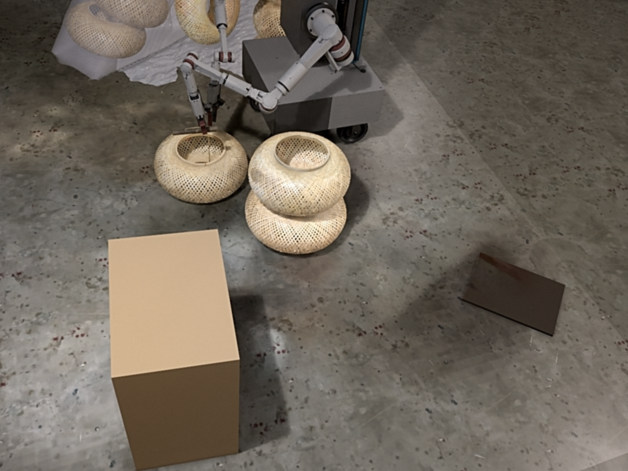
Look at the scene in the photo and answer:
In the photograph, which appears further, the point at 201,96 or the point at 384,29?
the point at 384,29

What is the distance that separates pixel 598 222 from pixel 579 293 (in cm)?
51.4

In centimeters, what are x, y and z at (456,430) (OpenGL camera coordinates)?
(52.9, -72.3, -240.6)

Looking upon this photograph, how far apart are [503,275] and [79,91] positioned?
7.935 feet

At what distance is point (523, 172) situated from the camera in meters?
3.444

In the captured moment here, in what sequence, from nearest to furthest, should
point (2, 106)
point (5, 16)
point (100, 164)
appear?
point (100, 164), point (2, 106), point (5, 16)

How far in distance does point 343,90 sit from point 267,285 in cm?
102.4

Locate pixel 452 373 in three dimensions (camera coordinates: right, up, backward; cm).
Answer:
(55.0, -54.8, -256.9)

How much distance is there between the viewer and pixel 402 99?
3.791 meters

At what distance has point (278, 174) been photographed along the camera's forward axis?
8.636ft

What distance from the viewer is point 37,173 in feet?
10.191

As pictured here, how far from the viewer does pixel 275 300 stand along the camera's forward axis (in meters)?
2.730

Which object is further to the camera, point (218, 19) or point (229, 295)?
point (218, 19)

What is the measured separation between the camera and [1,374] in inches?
94.15

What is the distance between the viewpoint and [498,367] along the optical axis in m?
2.609

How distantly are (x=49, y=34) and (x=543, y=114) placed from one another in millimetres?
2967

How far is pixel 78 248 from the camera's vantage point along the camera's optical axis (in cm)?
282.2
